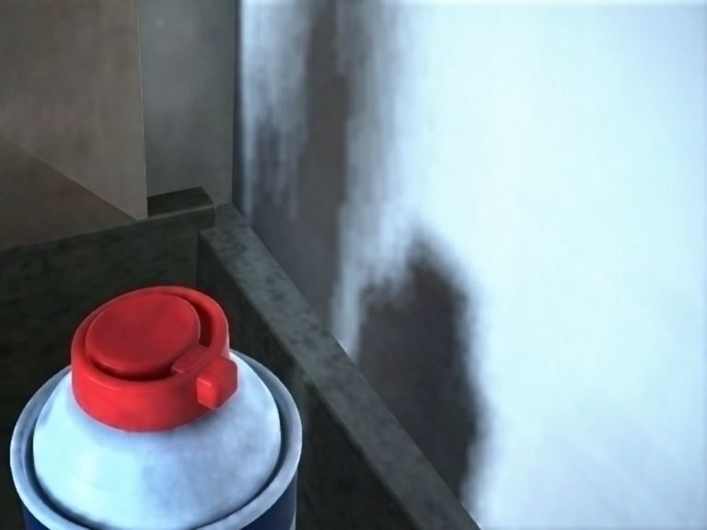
Please compare pixel (140, 346) and pixel (353, 106) and say which is nearer to the camera. Answer in a sentence.
Weighing pixel (140, 346) against pixel (353, 106) for camera distance, the nearer is pixel (140, 346).
From the camera, how far is pixel (653, 111) (inches)? Answer in a sentence.
The distance from the camera to pixel (653, 111) is 7.0 inches.
Camera-to-pixel (168, 500) range (inches)? Answer in a sentence.
In camera coordinates, pixel (168, 500) has a depth of 8.0 inches.
